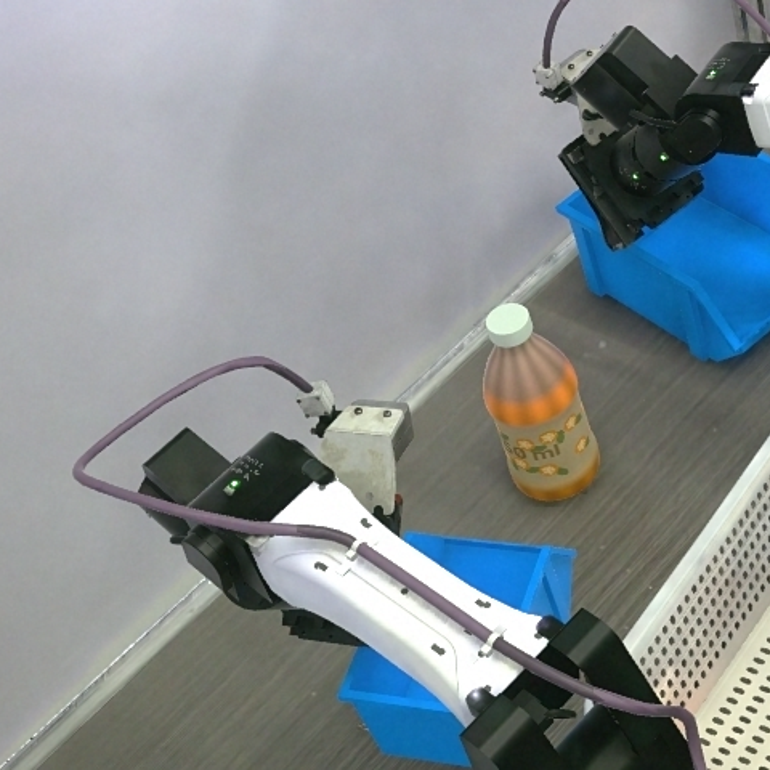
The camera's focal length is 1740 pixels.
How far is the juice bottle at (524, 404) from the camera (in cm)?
146.6
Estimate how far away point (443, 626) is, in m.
0.880
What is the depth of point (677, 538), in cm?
146.5
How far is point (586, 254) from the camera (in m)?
1.652
